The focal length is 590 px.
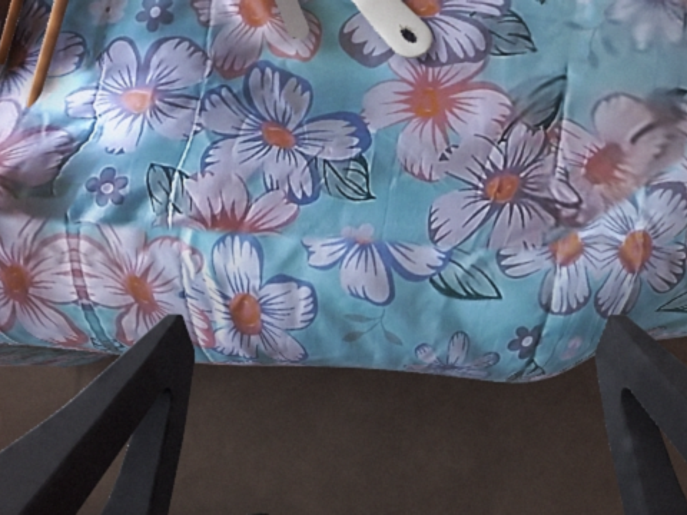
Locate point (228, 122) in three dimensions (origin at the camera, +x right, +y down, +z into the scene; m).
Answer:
(-0.056, -0.067, 0.293)

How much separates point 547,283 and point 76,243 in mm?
229

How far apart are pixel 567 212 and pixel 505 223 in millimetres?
32

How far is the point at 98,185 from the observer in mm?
290

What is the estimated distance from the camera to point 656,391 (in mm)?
99

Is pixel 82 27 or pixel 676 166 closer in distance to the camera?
pixel 676 166

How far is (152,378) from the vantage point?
0.360 ft

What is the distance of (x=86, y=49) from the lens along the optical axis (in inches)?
12.07

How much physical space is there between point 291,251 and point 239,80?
0.300ft

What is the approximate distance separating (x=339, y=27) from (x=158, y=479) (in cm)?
24.6

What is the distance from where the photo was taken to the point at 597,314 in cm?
28.7

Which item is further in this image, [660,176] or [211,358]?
[211,358]

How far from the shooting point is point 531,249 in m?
0.27

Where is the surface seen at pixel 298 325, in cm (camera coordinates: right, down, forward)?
(-2.3, 3.5, 30.4)

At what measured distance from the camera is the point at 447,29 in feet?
0.96

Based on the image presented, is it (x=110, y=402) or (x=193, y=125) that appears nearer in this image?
(x=110, y=402)

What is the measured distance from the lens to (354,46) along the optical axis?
298mm
